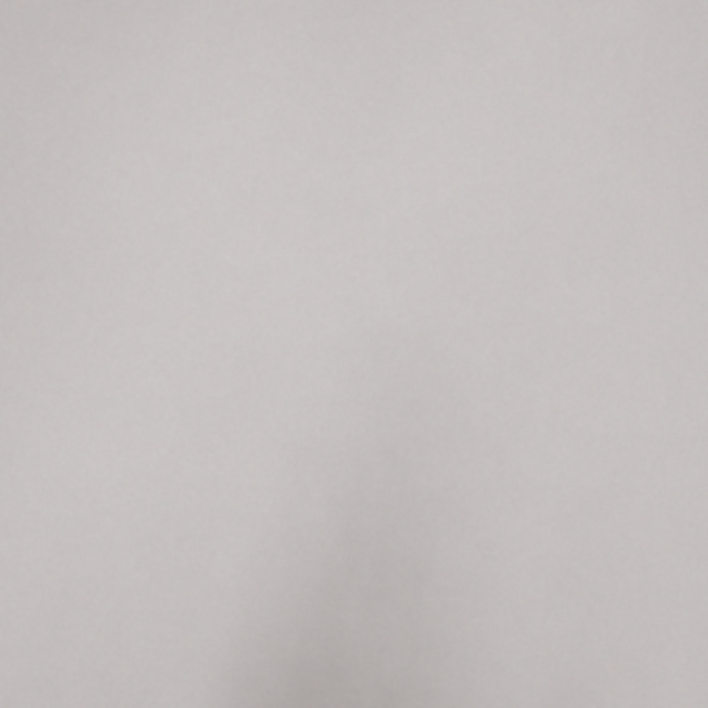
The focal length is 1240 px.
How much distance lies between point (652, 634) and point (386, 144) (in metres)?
0.089

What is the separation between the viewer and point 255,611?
0.583ft

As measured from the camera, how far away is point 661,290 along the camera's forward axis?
200mm

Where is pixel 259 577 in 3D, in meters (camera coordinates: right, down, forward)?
(-0.014, 0.033, 0.180)

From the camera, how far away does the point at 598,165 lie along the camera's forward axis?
0.208 m

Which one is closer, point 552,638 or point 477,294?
point 552,638

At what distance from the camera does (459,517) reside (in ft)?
0.604

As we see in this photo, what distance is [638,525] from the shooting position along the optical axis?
0.184m

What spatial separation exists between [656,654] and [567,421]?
1.44 inches

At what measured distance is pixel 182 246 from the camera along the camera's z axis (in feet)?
0.656

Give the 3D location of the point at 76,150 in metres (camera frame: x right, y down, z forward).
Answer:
(-0.046, -0.034, 0.206)

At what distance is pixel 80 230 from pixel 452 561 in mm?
80

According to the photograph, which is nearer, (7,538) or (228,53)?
(7,538)

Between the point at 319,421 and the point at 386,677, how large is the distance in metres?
0.039

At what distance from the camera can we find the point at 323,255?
7.88 inches

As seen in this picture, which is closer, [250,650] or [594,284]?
[250,650]

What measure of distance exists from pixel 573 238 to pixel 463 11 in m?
0.047

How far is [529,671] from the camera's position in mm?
176

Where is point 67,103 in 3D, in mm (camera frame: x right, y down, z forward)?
(-49, -43, 210)

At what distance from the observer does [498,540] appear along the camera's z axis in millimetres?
183

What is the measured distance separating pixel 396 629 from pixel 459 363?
0.043 metres
